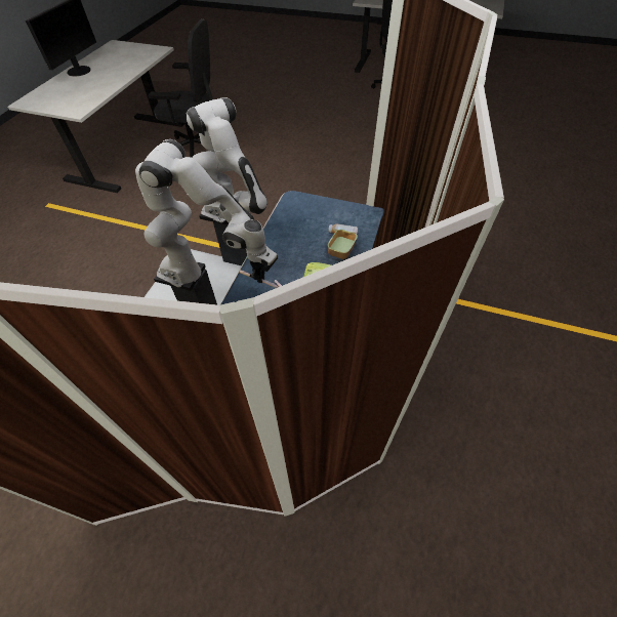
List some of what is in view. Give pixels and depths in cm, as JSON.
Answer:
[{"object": "folding screen", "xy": [161, 385], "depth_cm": 92.4}, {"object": "brown open box", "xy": [343, 242], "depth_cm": 217.2}]

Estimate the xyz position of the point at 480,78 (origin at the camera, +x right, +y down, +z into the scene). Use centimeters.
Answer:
(47.8, -64.1, 111.1)

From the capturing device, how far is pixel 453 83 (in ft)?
5.560

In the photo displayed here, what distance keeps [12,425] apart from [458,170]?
1491 millimetres

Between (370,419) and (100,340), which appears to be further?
(370,419)

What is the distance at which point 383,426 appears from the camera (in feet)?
5.456

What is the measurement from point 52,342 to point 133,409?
0.334m

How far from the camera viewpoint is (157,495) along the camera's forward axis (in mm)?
1912

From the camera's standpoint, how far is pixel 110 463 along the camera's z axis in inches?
58.38

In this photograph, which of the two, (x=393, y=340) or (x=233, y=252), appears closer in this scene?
(x=393, y=340)

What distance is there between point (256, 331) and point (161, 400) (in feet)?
1.458

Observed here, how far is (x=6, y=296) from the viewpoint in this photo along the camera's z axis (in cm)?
68.8

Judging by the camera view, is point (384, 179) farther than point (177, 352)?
Yes

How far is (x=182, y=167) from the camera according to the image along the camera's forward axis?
1.444 m

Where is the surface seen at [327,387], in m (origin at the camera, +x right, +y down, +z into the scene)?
(0.050, 0.210, 1.066)

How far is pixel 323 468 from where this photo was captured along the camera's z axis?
1.690m

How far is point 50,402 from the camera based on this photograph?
1070 millimetres

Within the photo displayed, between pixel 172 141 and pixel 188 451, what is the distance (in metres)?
1.127
